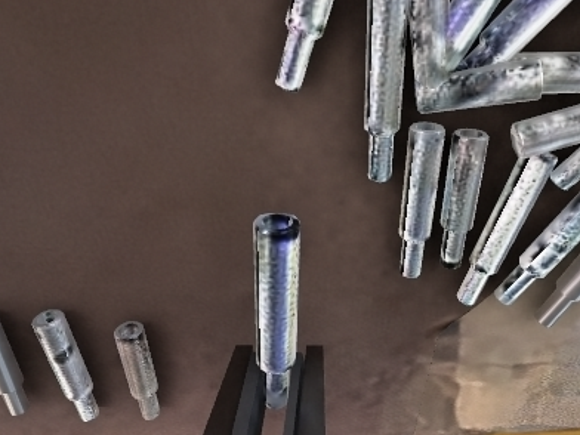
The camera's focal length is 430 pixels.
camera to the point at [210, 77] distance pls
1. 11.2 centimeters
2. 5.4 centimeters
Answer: 1.
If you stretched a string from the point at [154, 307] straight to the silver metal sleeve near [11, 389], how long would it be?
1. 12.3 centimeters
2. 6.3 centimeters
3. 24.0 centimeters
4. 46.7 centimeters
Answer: 2.
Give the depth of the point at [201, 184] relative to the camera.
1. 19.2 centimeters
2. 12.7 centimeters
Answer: 2.
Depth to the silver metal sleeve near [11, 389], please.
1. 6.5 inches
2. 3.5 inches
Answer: 1.
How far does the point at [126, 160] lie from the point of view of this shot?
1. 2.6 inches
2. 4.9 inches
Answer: 2.
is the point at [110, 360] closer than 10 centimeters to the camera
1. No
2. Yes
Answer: 1.
